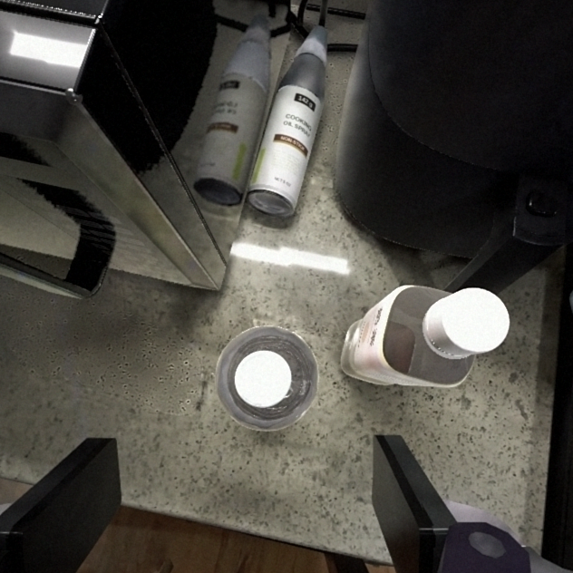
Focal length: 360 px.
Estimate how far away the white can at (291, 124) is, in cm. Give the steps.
Physical span ≈ 21.5 cm
Edge pixels: (267, 214), (319, 25)
Apparent span = √((319 - 267)² + (214 - 25)²) = 196 px
Depth = focal length × physical span / apparent span = 360 × 21.5 / 196 = 39.5 cm
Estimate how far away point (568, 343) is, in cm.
37.2
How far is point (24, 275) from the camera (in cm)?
24.0
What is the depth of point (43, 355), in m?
0.380
